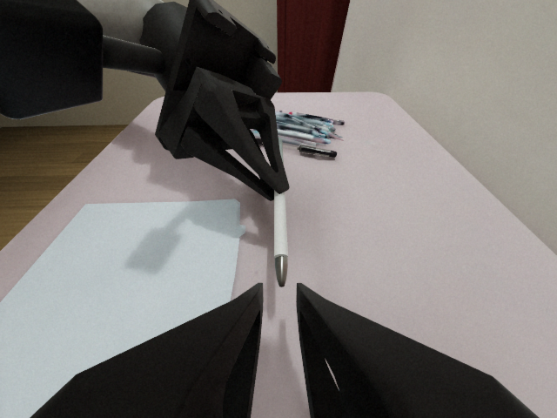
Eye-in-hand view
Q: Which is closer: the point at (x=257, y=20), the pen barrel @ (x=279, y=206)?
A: The pen barrel @ (x=279, y=206), it seems.
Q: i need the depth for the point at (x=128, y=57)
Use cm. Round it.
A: Around 9cm.
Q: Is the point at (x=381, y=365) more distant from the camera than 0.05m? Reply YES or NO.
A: NO.
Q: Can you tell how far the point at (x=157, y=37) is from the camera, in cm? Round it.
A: Maybe 11cm.
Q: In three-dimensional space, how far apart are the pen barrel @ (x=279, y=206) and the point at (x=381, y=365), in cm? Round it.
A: Close to 10cm.
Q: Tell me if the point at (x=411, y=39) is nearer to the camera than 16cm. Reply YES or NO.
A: NO.
